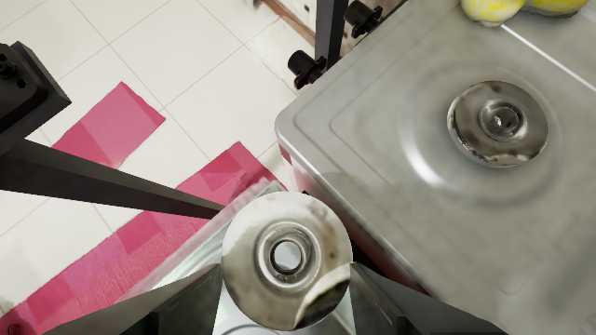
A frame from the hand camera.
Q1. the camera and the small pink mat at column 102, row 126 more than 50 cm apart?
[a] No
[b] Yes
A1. b

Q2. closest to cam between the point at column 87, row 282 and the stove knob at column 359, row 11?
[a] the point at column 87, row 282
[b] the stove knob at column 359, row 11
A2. b

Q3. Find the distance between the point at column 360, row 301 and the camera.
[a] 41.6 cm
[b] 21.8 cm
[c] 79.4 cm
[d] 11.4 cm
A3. d

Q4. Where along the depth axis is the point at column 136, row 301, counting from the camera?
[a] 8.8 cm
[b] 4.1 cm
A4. a

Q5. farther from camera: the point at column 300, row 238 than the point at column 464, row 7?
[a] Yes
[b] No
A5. b

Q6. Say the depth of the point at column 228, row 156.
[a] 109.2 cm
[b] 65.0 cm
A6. a

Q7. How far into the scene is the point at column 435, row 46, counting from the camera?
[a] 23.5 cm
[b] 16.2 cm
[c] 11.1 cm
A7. a

